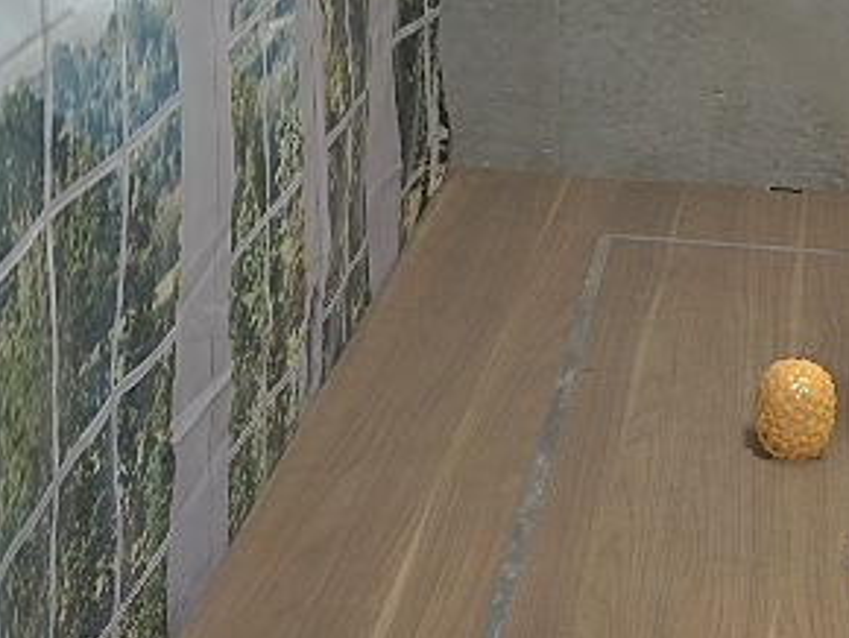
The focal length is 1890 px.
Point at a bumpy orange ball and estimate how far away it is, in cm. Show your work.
Pixel: (803, 417)
Endpoints: (794, 359), (794, 458)
Span in pixels = 458 - 359 = 99 px
True span ~ 10.3 cm
Distance = focal length * true span / span in pixels = 1890 * 10.3 / 99 = 196.6 cm
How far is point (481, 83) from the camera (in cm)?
271.1
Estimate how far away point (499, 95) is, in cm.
271.4
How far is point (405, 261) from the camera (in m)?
2.434
